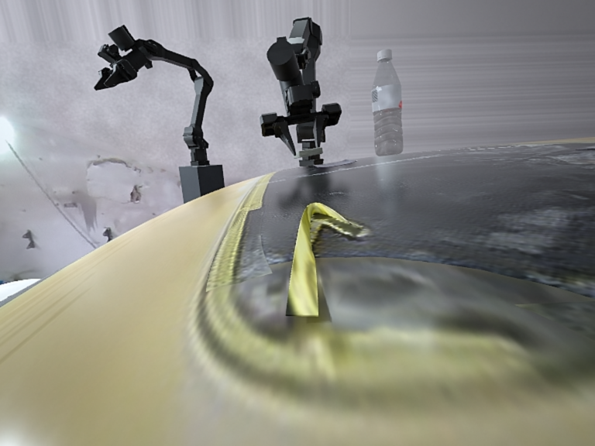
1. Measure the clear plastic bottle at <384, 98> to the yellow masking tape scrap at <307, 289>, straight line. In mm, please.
618 millimeters
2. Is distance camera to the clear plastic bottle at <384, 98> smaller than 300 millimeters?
No
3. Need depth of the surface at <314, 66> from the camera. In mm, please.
881 millimeters
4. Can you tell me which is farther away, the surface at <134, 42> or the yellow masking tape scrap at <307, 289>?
The surface at <134, 42>
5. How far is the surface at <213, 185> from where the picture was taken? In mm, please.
1324 millimeters
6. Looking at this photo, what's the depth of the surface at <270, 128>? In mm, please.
664 millimeters
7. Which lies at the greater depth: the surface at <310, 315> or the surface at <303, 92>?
The surface at <303, 92>
